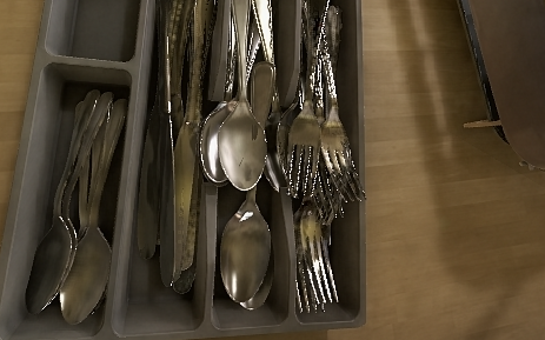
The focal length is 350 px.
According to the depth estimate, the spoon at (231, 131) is 29.6 centimetres from the camera.
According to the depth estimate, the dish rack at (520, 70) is 29.2 centimetres from the camera.
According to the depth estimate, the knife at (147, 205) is 28.9 centimetres from the camera.
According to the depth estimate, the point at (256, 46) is 30.7 centimetres from the camera.
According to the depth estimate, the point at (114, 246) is 25.1 centimetres from the camera.
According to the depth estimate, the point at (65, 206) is 26.3 centimetres from the camera.
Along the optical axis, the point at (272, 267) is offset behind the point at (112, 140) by 4.5 centimetres.
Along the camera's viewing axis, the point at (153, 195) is 28.7 centimetres out.
